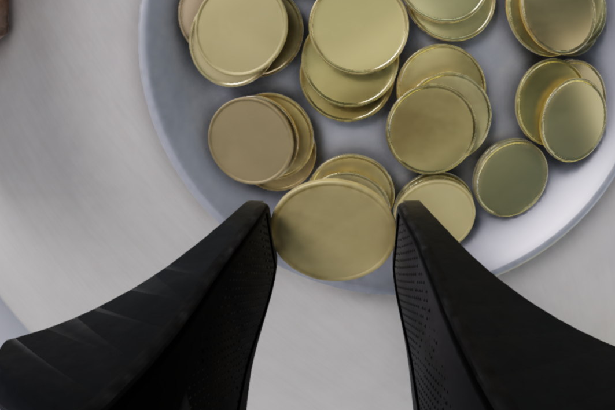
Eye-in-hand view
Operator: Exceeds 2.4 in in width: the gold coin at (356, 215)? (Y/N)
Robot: N
